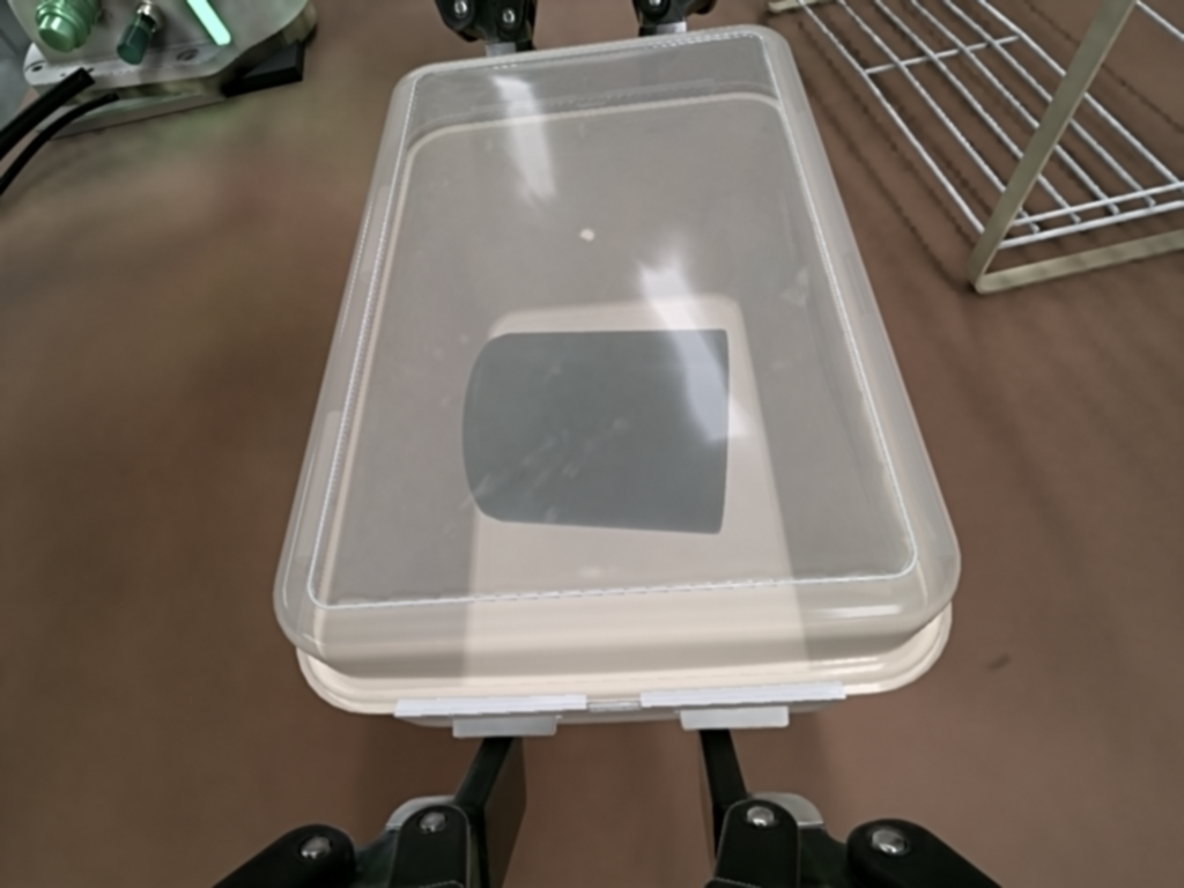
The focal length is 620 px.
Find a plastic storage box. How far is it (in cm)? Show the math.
Pixel: (671, 402)
Edge pixels: (309, 432), (895, 358)
Span in pixels = sqrt((895 - 309)**2 + (432 - 358)**2) = 591 px
Actual span ~ 13.4 cm
Depth = focal length * actual span / span in pixels = 620 * 13.4 / 591 = 14.1 cm
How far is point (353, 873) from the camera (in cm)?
10.1
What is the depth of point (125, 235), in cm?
40.9
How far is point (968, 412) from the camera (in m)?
0.278
